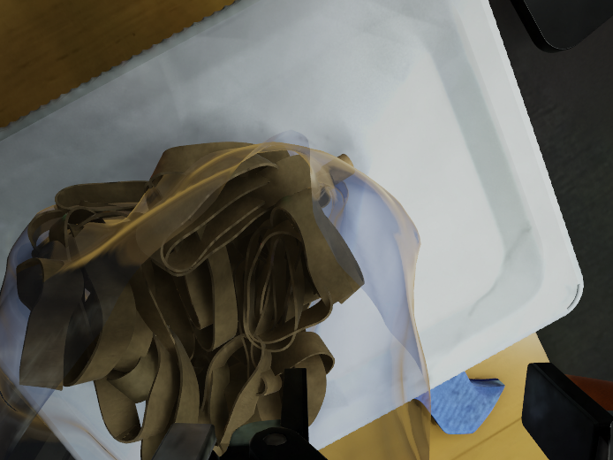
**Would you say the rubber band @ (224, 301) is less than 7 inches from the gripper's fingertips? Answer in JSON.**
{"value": true}

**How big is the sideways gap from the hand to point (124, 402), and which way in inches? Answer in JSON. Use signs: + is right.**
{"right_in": -4.0}

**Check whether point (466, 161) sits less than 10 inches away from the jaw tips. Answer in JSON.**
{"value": true}

